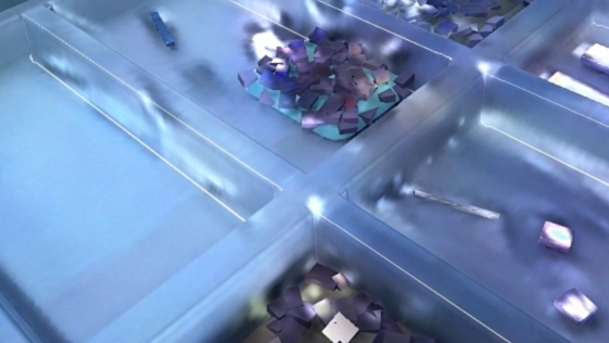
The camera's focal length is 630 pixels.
distance from the spot at column 515, row 97 to the small blue bar @ column 154, row 18 is roughly 6.7 in
The camera is separated from the small blue bar @ column 154, row 18 by 11.8 in.
For the spot at column 316, row 45 versus the spot at column 319, row 168, the deeper object is the spot at column 316, row 45.
Between the spot at column 51, row 92 and the spot at column 388, row 286, the lens is nearest to the spot at column 388, row 286.
The range from the camera to the small shield @ column 586, row 309 is 6.8 in.
In camera coordinates, the spot at column 590, row 299 has a depth of 7.1 in.
